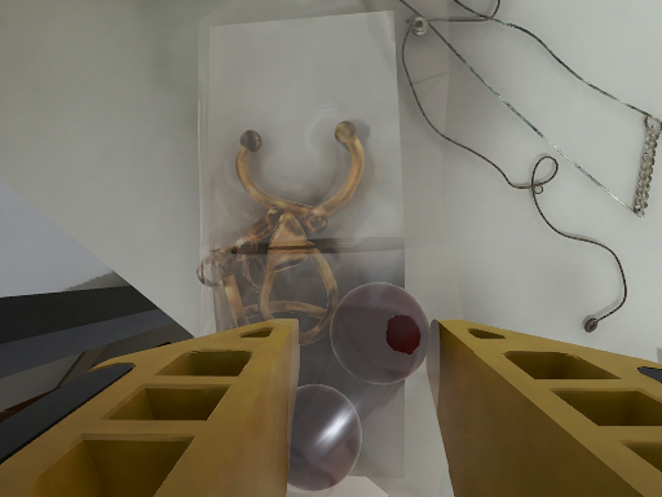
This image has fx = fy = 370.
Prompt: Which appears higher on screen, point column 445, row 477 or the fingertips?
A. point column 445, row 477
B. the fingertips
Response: B

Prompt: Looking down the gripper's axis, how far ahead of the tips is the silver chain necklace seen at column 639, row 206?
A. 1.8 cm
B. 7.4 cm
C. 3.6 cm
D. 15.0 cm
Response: B

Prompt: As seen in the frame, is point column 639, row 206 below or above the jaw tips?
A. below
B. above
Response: B

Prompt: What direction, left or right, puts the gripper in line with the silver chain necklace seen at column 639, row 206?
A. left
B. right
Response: B

